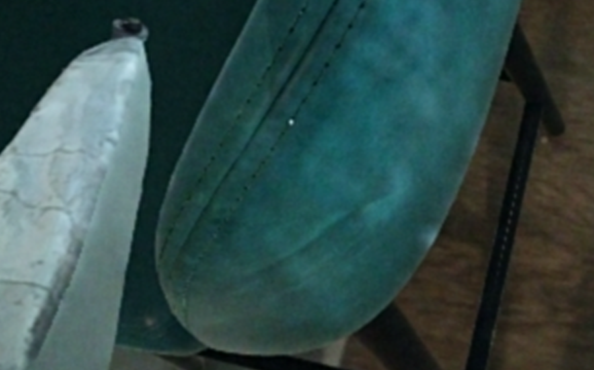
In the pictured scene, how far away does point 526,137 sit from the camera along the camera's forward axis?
857mm

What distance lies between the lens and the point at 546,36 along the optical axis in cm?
103.8

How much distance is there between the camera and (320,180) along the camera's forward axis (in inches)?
7.76

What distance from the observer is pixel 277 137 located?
0.567ft

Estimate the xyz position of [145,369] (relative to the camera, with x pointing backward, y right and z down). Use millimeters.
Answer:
(-1048, -191, 233)

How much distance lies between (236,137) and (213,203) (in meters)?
0.022

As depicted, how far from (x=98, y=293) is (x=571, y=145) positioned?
95.7 cm

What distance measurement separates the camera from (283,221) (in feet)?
0.673

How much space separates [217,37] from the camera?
410 mm

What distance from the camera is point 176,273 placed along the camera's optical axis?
0.228 meters

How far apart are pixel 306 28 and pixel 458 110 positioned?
0.117 meters

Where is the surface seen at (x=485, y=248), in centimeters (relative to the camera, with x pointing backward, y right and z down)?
(-96.7, 22.8, 7.6)

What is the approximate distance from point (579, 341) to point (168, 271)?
769 mm

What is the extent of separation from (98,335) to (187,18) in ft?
1.119

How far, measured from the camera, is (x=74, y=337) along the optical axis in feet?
0.287

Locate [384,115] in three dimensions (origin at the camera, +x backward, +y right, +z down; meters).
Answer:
(-0.198, 0.022, -0.017)

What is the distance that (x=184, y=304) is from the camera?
26.4 cm
